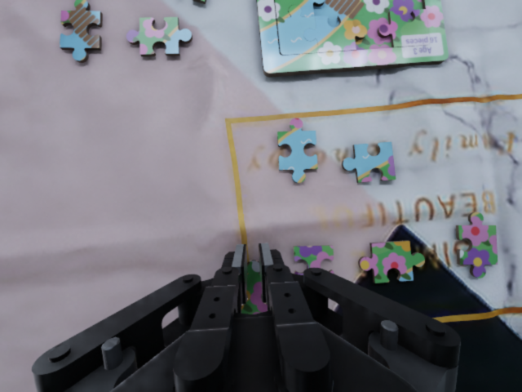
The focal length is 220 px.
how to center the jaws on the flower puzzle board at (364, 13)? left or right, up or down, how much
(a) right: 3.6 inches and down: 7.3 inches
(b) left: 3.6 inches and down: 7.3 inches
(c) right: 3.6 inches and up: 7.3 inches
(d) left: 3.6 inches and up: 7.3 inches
(c)
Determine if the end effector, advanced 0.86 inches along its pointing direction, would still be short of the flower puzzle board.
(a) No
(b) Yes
(b)
